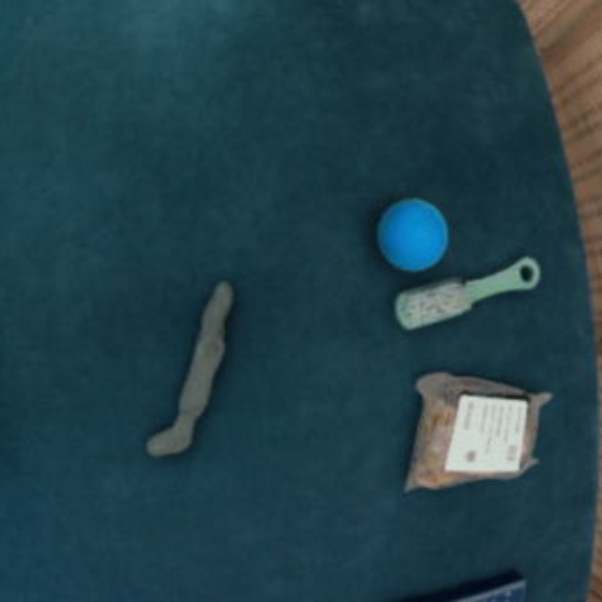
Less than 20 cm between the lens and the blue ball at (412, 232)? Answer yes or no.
no

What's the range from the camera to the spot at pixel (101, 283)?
about 42.1 cm

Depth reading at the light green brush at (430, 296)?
about 44.7 cm

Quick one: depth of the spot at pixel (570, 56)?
about 62.6 cm

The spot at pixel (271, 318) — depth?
about 44.2 cm

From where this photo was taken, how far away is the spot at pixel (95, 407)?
about 41.4 cm

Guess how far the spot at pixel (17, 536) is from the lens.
about 39.3 cm

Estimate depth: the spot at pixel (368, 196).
about 46.2 cm

